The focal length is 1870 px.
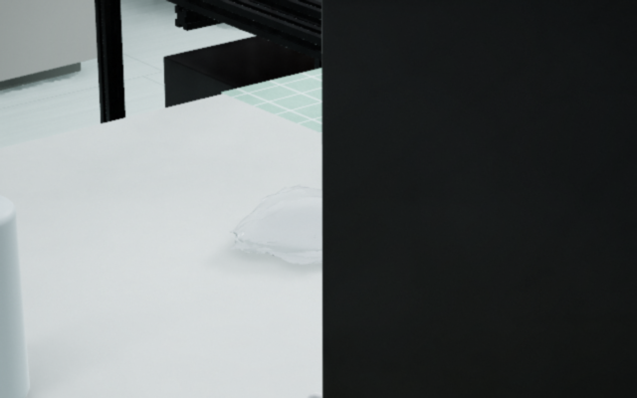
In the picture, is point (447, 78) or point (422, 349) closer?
point (447, 78)

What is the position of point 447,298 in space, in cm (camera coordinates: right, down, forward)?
(6.9, 5.3, 100.0)

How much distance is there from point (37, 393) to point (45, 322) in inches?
4.98

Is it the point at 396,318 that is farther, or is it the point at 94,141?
the point at 94,141

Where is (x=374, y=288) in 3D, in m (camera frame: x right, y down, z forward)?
(0.031, 0.049, 1.023)

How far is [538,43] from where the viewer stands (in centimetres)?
92.1

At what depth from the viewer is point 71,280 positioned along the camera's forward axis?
164.9cm

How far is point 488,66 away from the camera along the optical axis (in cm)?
94.0

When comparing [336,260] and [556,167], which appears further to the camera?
[336,260]

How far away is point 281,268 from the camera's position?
5.485ft

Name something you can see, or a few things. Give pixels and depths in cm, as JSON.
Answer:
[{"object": "clear plastic bag", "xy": [284, 233], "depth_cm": 168.6}]

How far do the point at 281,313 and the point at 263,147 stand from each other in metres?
0.405

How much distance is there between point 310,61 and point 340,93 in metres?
1.970

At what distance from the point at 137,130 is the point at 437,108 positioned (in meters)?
1.075

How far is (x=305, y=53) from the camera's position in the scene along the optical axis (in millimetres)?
2402

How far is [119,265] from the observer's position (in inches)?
66.11

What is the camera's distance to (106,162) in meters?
1.920

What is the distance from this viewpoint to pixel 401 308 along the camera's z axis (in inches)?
40.06
